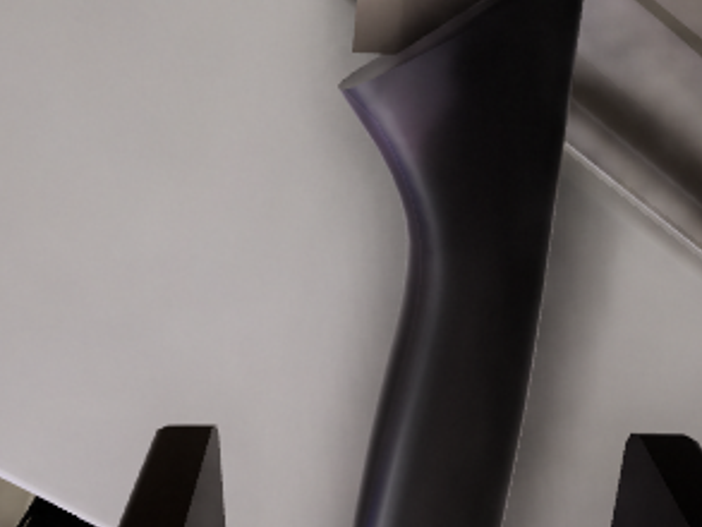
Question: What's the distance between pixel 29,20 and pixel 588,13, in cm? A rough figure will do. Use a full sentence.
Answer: The distance separating pixel 29,20 and pixel 588,13 is roughly 17 cm.

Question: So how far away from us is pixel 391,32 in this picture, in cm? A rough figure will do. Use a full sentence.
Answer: Measured from the camera, pixel 391,32 is 10 cm away.

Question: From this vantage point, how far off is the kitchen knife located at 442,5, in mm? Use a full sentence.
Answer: The estimated depth of the kitchen knife located at 442,5 from the camera is 97 mm.

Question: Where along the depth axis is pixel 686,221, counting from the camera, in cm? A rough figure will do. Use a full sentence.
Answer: The range from the camera to pixel 686,221 is 14 cm.

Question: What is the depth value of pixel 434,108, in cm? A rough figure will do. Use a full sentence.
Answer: Along the camera's viewing axis, pixel 434,108 is 9 cm out.

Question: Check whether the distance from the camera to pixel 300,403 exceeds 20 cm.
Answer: nope

